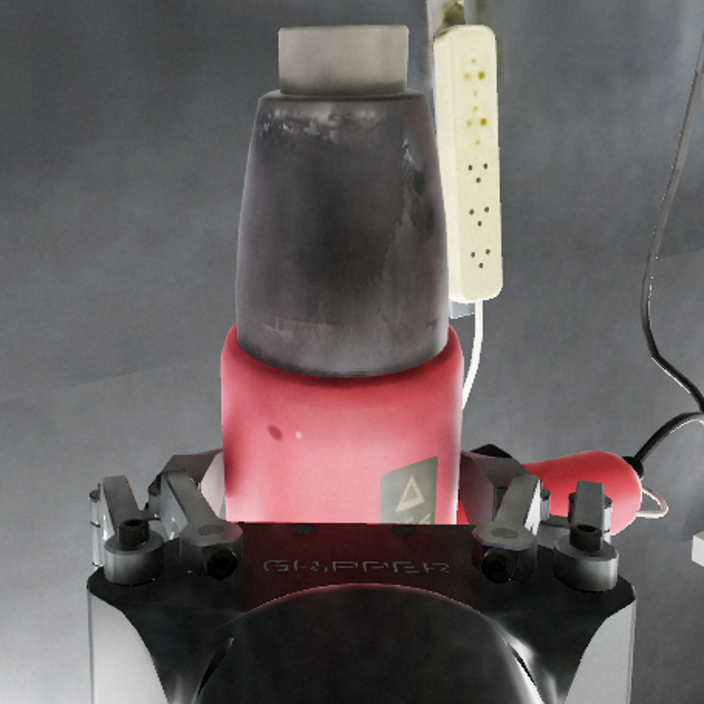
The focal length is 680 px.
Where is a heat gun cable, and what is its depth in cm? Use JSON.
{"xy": [689, 123], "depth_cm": 30.3}
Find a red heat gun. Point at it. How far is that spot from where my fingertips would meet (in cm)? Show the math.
Where the fingertips would meet: pixel (339, 450), depth ≈ 23.3 cm
Red heat gun: pixel (313, 237), depth ≈ 16.2 cm
Ahead = object depth - fingertip depth = 16.2 - 23.3 = -7.1 cm
Right of the fingertips ≈ -1.0 cm
Down from the fingertips ≈ -6.3 cm
Total distance = √(ahead² + right² + down²) = √((-7.1)² + (-1.0)² + (-6.3)²) = 9.5 cm
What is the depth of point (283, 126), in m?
0.16
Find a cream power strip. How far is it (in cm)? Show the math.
Pixel: (477, 205)
Edge pixels: (463, 24), (477, 301)
Apparent size = √((477 - 463)² + (301 - 24)²) = 277 px
True size ≈ 24.7 cm
Distance from the camera = focal length × true size / apparent size = 680 × 24.7 / 277 = 60.6 cm
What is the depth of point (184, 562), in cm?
11.9
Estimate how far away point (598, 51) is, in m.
0.76
